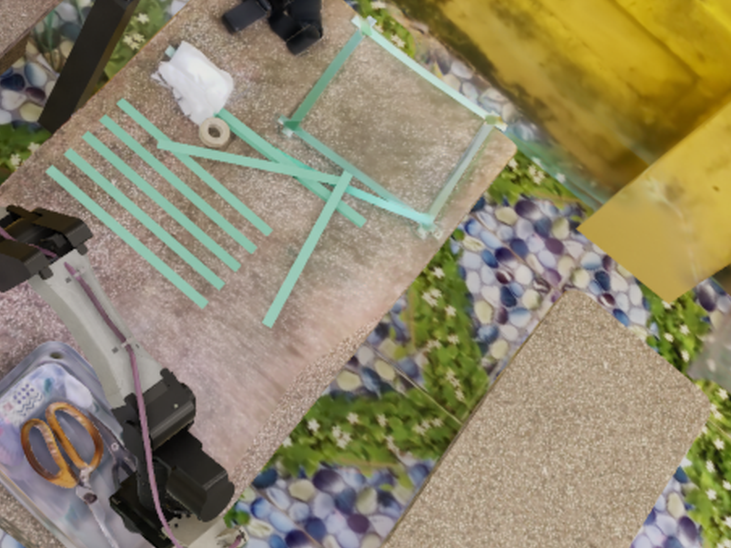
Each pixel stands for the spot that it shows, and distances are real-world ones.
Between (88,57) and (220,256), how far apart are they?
0.593m

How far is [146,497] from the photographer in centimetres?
194.1

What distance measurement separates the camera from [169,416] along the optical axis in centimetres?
184.0

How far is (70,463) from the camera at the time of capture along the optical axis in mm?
2111

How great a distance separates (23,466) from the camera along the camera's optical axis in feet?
6.839

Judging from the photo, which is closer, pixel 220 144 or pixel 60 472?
pixel 60 472

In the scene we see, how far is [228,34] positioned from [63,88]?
0.490 metres

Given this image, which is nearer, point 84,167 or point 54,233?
point 54,233

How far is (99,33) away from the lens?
2.655m

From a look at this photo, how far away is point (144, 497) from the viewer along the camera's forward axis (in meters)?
1.944

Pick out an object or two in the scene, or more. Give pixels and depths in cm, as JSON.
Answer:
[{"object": "brown handled scissors", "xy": [96, 508], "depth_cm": 208.9}, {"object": "mint-green strip", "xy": [84, 168], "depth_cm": 228.2}, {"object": "green strip", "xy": [164, 201], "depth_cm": 231.2}]

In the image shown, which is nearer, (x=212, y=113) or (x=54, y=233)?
(x=54, y=233)

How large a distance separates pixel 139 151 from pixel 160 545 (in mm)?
635

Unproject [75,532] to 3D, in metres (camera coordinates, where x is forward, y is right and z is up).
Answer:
(2.078, -0.374, -0.333)

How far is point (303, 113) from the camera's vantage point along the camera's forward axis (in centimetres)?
246.4

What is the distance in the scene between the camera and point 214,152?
7.780 ft

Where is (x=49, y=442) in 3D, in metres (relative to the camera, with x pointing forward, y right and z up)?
(2.092, -0.410, -0.218)

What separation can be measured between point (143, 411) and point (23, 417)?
0.353 meters
